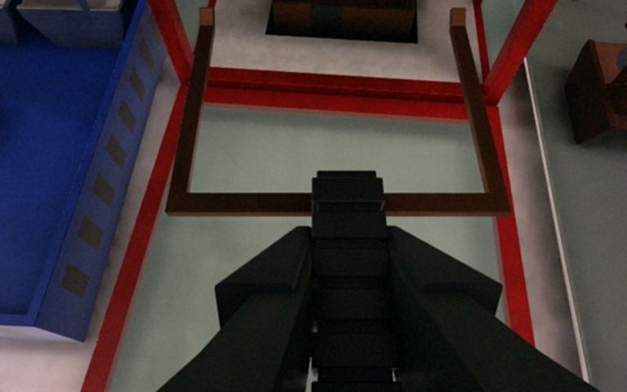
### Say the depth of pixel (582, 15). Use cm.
Roughly 25.7cm from the viewpoint.

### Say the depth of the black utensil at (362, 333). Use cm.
Roughly 6.9cm from the viewpoint.

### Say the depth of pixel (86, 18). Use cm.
Roughly 22.4cm from the viewpoint.

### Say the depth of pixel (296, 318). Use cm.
Roughly 5.7cm from the viewpoint.

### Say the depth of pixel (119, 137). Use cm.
Roughly 19.3cm from the viewpoint.

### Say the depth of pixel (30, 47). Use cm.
Roughly 24.3cm from the viewpoint.

